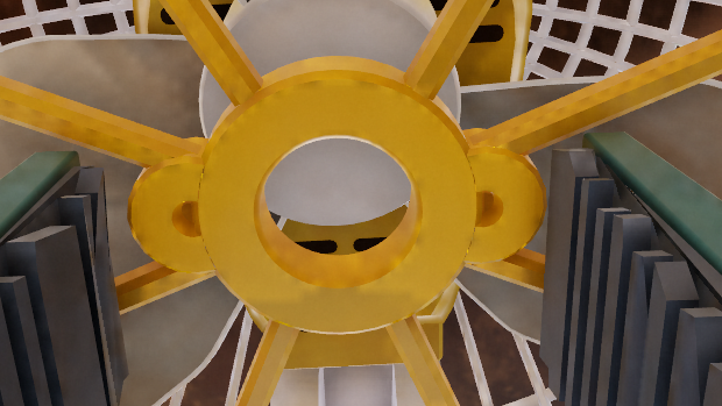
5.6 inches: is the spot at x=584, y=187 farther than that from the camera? No.
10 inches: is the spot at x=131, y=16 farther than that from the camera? No.
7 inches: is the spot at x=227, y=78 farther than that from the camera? No.
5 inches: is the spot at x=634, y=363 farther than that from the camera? No.
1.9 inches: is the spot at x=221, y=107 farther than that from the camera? Yes.
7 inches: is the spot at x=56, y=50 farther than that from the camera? No.
